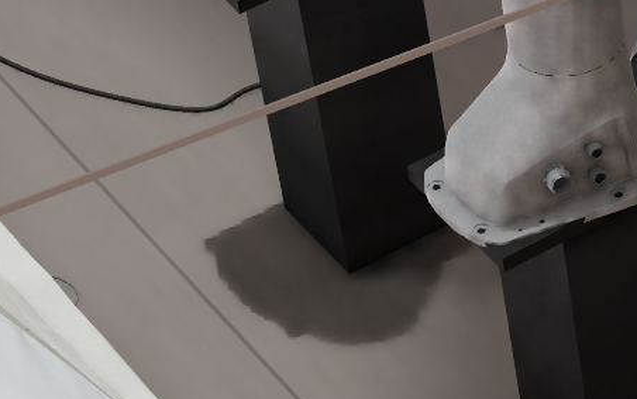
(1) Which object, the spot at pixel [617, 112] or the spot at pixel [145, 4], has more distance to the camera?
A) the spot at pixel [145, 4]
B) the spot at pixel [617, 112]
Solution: A
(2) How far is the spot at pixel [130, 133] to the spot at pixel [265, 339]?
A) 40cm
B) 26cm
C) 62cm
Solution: A
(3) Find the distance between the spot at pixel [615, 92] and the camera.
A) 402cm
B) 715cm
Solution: A
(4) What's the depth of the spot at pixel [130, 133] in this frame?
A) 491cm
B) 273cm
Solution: A
